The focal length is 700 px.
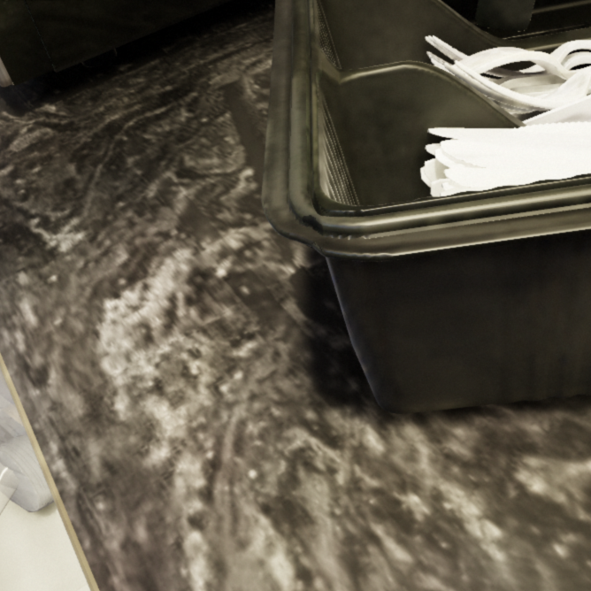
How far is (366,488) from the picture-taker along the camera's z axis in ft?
0.620

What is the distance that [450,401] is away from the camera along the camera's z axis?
0.654 feet

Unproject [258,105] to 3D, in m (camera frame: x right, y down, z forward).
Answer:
(-0.020, -0.102, 0.378)

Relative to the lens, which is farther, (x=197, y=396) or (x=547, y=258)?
(x=197, y=396)

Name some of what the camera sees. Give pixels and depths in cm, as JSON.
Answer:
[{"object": "plastic fork", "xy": [568, 46], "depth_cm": 28.7}, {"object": "white plastic utensil", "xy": [496, 55], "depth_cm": 26.4}]

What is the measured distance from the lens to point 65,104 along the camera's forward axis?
1.415 feet

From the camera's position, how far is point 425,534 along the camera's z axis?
0.176 meters

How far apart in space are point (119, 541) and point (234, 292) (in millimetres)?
103

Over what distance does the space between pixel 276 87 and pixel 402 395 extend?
99 millimetres

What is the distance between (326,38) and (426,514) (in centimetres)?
18.6

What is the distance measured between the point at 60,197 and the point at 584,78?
23.9cm

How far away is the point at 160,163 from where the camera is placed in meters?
0.351

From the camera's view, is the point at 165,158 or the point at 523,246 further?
the point at 165,158

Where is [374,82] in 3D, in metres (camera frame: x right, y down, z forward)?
(0.025, -0.066, 0.219)

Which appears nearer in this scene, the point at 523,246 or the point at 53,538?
the point at 523,246

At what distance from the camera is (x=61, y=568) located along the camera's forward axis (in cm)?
38.2

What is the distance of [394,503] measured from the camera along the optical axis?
0.603 ft

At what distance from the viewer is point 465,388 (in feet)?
0.639
